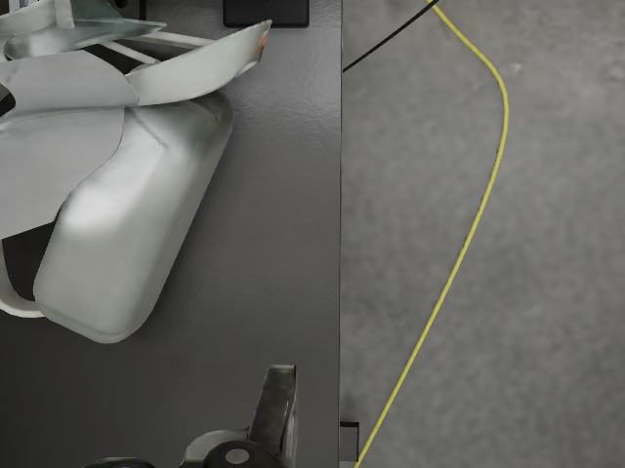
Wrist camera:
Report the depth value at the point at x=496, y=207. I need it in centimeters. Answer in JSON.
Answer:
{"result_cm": 122.6}
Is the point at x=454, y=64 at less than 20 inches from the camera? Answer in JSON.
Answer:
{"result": false}
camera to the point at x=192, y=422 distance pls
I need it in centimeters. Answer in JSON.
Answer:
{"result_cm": 47.7}
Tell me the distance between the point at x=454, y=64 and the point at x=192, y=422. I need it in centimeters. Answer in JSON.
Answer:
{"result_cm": 92.8}
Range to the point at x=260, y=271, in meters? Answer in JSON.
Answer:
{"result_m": 0.458}
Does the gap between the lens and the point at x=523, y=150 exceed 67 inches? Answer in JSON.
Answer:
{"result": false}
